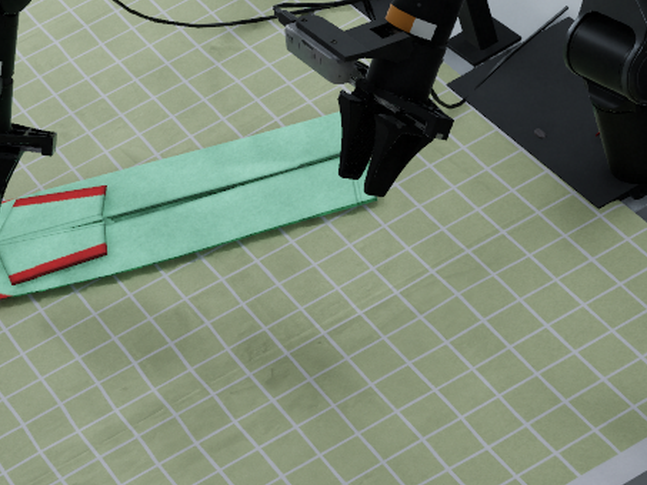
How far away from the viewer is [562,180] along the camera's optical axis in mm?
2473

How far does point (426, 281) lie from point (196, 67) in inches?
19.37

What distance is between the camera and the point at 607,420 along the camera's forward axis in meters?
2.207

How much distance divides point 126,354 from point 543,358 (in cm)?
40.5

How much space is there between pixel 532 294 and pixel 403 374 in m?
0.140

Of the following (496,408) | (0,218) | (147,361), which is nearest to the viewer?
(496,408)

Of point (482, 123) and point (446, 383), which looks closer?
point (446, 383)

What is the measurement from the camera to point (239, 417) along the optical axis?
2335 millimetres

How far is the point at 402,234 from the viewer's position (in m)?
2.474

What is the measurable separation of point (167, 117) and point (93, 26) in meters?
0.228

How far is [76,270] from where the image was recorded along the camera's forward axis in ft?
8.367

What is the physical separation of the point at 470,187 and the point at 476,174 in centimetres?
1.9

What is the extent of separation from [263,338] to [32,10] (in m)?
0.712

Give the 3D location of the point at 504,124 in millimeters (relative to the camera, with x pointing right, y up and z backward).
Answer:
(176, 114, -2561)

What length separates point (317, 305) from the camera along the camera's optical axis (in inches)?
95.50

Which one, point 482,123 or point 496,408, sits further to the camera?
point 482,123

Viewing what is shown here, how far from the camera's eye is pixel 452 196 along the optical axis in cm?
249.9

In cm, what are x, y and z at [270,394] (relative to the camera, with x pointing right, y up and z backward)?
(-4.7, -13.5, -234.7)

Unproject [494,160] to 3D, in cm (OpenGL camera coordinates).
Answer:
(16.4, 7.8, -252.4)

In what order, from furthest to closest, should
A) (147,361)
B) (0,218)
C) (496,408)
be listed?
(0,218) > (147,361) > (496,408)

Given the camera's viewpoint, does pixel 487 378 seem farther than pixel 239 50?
No

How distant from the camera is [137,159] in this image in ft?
8.810

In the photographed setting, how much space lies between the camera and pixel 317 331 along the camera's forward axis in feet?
7.865
